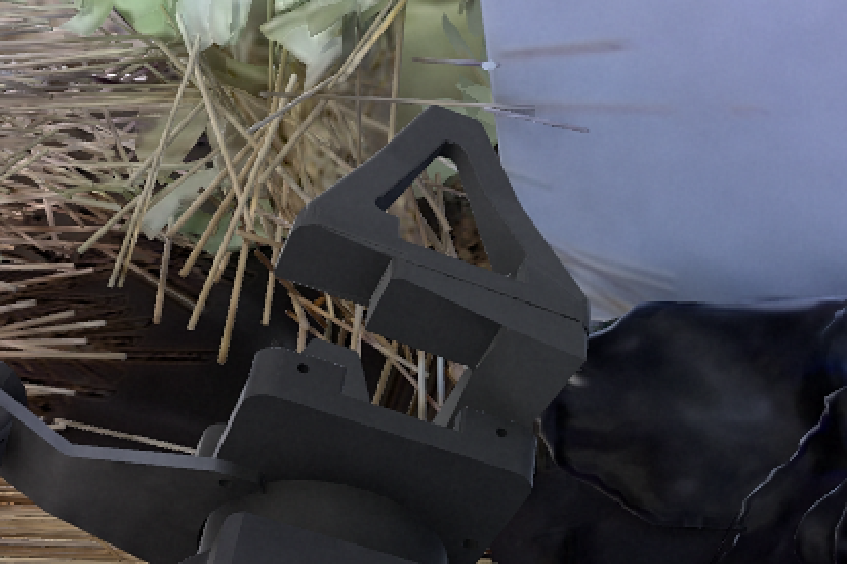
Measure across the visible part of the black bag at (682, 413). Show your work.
Actual size ≈ 13.8 cm
Endpoints: (597, 489), (815, 297)
Size in the image = √((815 - 597)² + (489 - 297)²) = 290 px
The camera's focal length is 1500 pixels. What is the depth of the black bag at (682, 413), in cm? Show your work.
Distance from the camera = focal length × actual size / size in the image = 1500 × 13.8 / 290 = 71.4 cm
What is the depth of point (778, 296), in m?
0.74
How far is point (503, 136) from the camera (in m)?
0.70
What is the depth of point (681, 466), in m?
0.67
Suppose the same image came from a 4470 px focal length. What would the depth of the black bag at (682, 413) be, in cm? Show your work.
Distance from the camera = focal length × actual size / size in the image = 4470 × 13.8 / 290 = 212.7 cm
